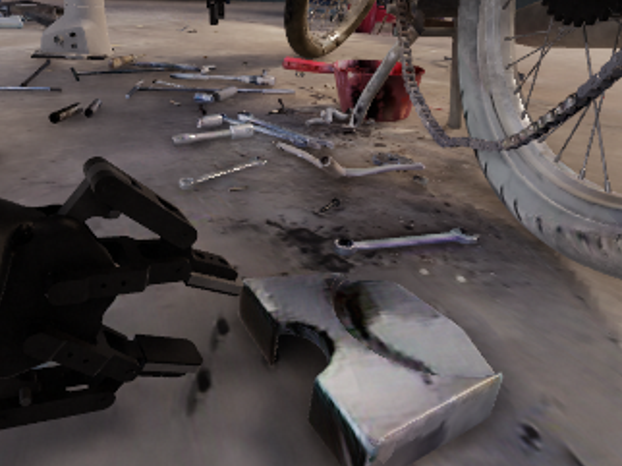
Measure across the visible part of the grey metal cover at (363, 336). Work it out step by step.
Actual size ≈ 13.6 cm
Edge pixels: (321, 272), (438, 448)
Size in the image = √((438 - 321)² + (448 - 272)²) = 211 px
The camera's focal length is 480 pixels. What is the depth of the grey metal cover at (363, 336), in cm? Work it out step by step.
Depth = focal length · actual size / size in the image = 480 · 13.6 / 211 = 30.9 cm
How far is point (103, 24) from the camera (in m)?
1.406
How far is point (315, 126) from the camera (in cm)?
86.4
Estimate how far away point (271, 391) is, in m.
0.311
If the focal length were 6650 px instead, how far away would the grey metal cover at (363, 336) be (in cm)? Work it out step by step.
Depth = focal length · actual size / size in the image = 6650 · 13.6 / 211 = 428.6 cm
